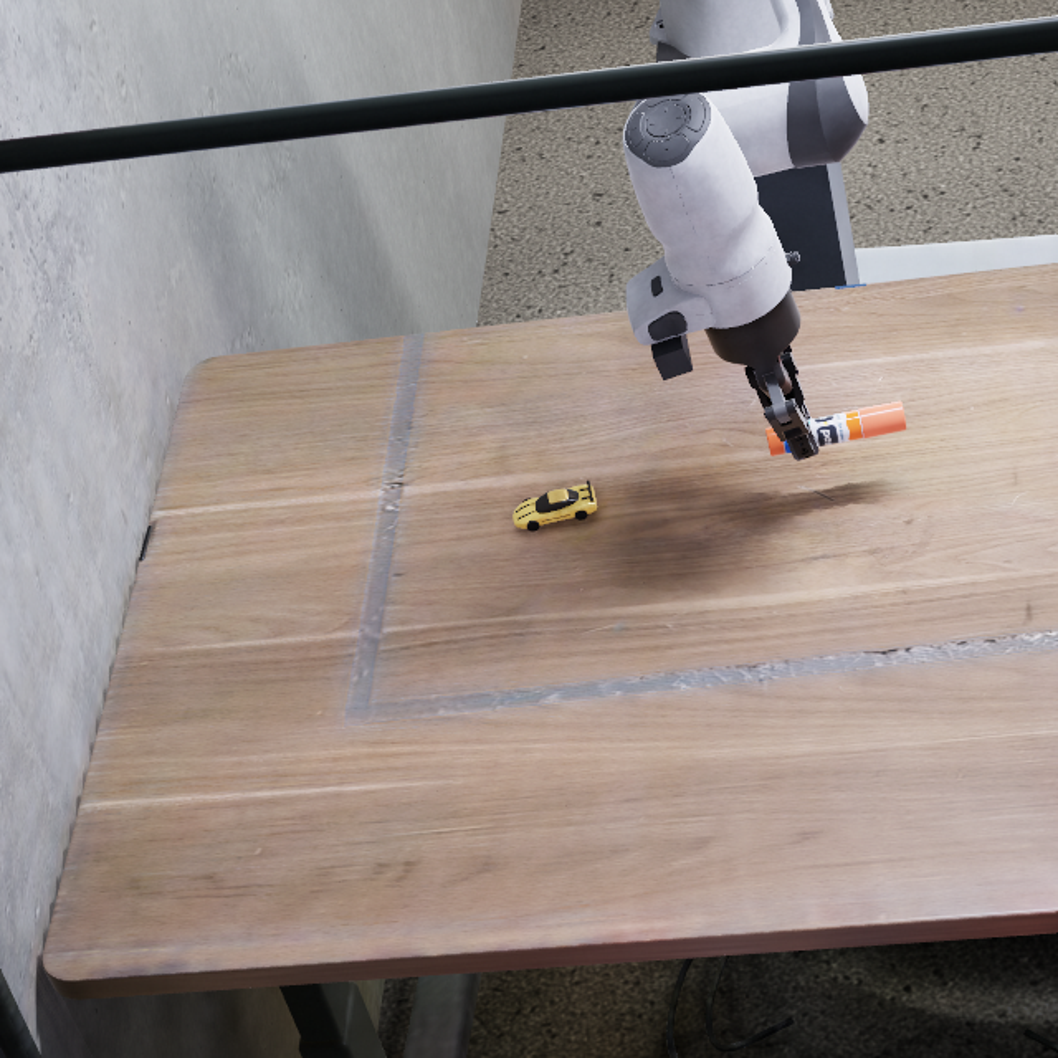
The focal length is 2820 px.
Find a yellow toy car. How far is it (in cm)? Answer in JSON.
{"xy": [534, 518], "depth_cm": 240.8}
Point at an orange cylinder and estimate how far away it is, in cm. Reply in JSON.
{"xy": [893, 415], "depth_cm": 231.4}
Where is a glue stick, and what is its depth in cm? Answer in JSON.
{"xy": [832, 424], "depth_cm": 231.9}
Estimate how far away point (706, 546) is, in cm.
235.7
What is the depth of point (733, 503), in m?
2.39
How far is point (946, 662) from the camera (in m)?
2.21
